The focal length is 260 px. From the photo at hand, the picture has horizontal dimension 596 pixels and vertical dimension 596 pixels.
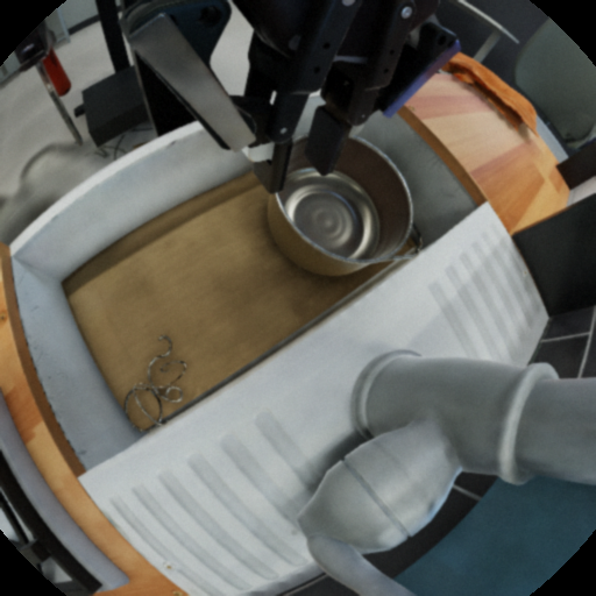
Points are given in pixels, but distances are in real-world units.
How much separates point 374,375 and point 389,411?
23 millimetres

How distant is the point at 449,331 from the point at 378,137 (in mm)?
202

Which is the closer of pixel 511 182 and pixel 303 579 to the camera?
pixel 303 579

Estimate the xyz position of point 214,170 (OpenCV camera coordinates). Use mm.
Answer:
(-69, -106, 191)

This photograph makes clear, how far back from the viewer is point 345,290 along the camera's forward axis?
232 mm

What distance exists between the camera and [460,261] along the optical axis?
0.452 feet

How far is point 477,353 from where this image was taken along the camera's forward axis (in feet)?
0.414

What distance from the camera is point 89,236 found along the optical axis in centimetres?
15.2

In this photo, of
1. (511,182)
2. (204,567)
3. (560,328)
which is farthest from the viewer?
(511,182)

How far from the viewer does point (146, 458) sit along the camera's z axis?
8.6 cm

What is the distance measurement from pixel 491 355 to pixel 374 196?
7.24 inches

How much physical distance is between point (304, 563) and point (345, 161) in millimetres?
308

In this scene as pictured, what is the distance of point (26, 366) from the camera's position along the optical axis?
8.3 cm

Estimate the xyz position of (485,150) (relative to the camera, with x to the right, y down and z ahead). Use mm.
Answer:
(187, -146, 181)

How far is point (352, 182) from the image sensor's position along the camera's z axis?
0.248 meters

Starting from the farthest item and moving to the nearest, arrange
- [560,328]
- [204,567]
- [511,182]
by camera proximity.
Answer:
[511,182], [560,328], [204,567]

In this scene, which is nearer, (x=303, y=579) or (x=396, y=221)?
(x=303, y=579)

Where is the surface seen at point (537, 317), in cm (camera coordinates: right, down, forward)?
(19.1, 1.5, 14.5)

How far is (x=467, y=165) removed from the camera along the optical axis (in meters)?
0.164

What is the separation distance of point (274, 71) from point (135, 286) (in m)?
0.187

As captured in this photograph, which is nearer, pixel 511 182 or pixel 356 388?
pixel 356 388

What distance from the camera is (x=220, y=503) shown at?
0.287 ft

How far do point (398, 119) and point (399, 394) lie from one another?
0.229 meters
